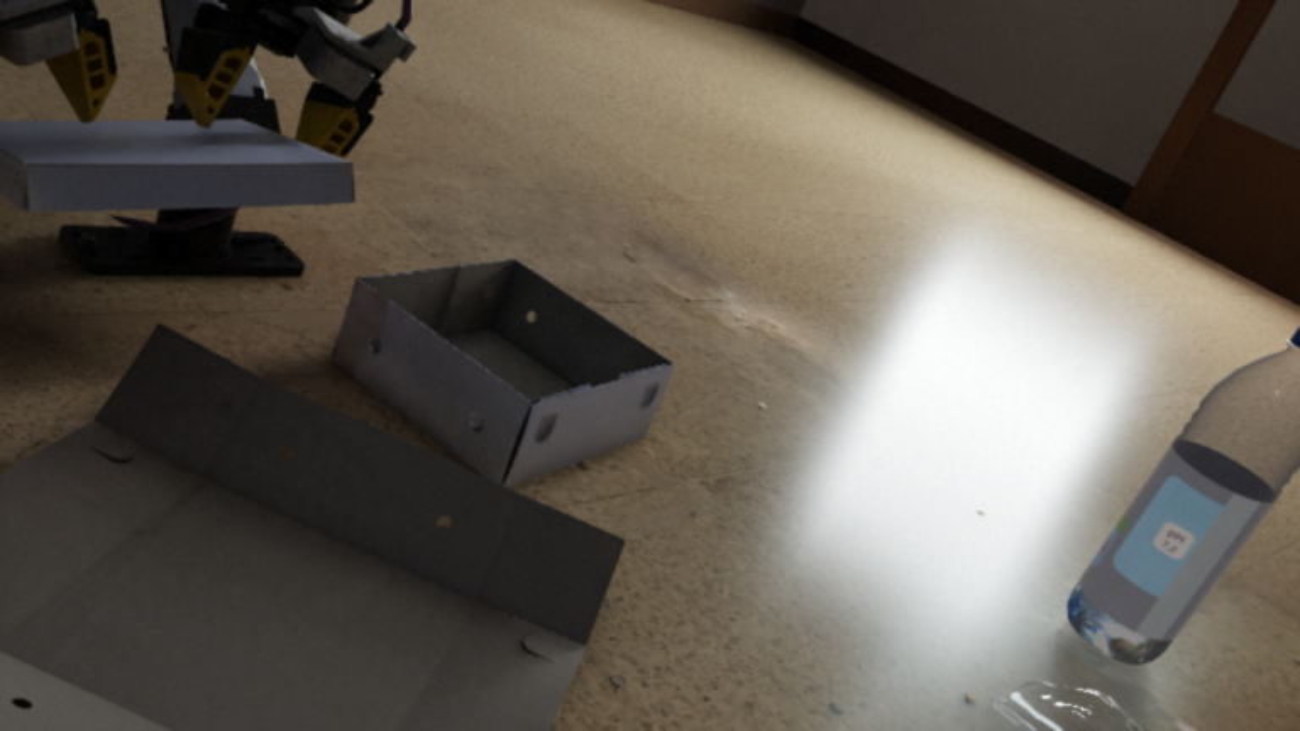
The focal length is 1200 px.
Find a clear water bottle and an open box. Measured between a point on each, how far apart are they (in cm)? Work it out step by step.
Clear water bottle: pixel (1222, 447), depth ≈ 95.9 cm
Open box: pixel (476, 317), depth ≈ 113.0 cm
Offset across the image ≈ 63.1 cm
Depth offset = 113.0 - 95.9 = 17.1 cm
Straight-line distance = √(offset across the image² + depth offset²) = √(63.1² + 17.1²) = 65.4 cm
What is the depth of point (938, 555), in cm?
109.5
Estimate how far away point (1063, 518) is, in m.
1.28
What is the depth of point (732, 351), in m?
1.35
